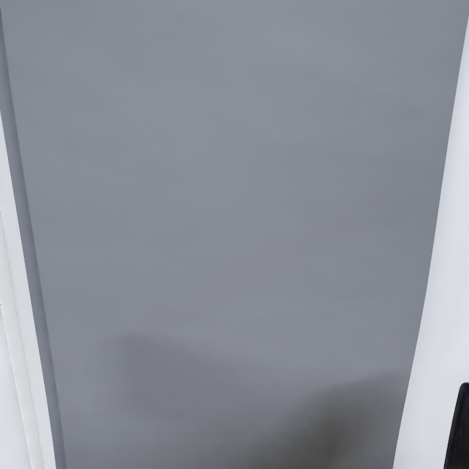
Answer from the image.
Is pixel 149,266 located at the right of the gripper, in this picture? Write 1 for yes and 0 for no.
0
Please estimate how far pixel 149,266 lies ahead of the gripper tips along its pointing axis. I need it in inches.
0.6 inches
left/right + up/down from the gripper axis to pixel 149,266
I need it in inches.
0.5 inches to the left, 0.6 inches up
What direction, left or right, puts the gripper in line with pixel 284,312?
right
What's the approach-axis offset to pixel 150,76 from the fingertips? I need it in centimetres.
1.7 centimetres
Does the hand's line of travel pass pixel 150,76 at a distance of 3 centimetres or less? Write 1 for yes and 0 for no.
0
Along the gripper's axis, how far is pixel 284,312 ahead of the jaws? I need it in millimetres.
17 millimetres
